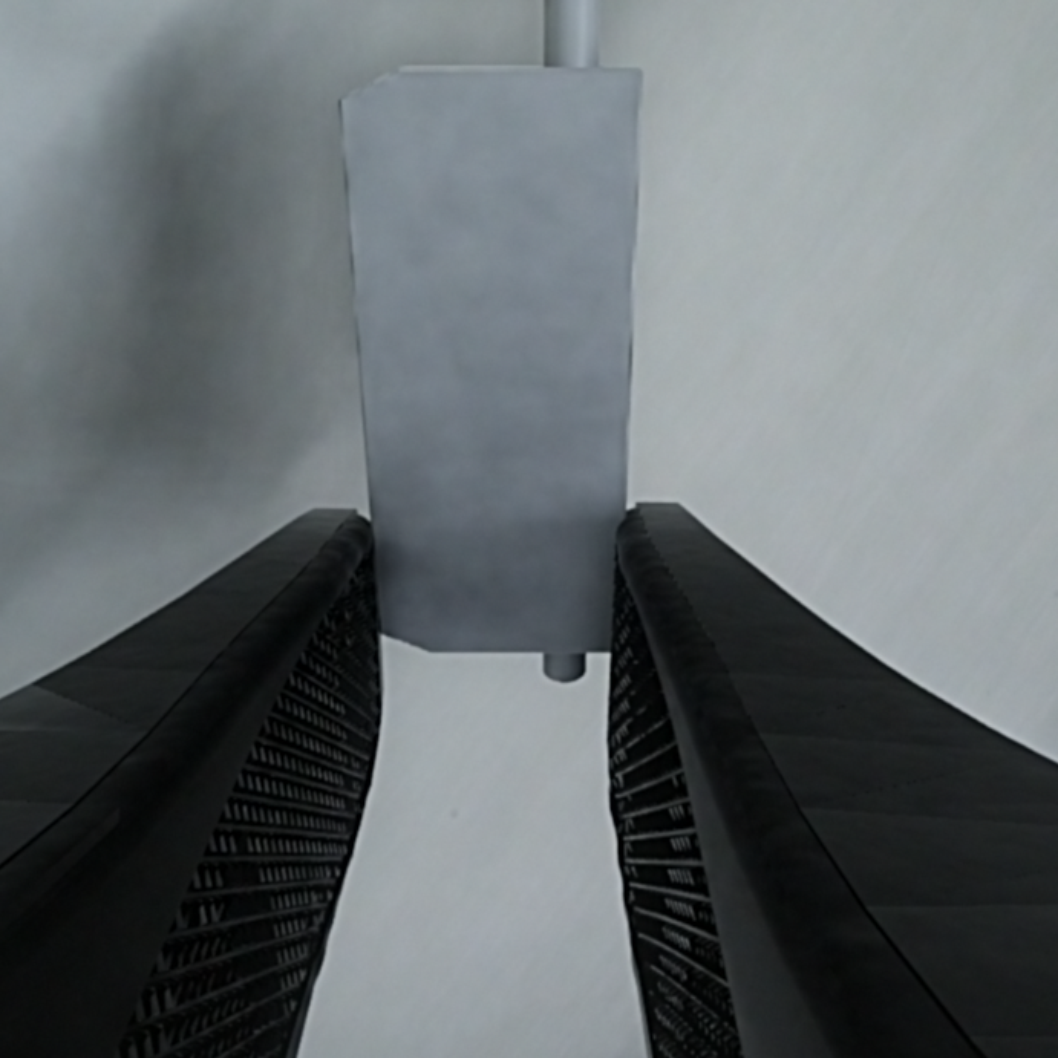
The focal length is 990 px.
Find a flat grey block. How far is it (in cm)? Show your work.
Pixel: (484, 343)
Edge pixels: (352, 289), (635, 278)
Apparent size = √((635 - 352)² + (289 - 278)²) = 283 px
Actual size ≈ 2.1 cm
Depth = focal length × actual size / apparent size = 990 × 2.1 / 283 = 7.3 cm
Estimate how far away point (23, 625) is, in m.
0.11
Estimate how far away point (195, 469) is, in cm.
11.2
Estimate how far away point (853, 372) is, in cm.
17.4
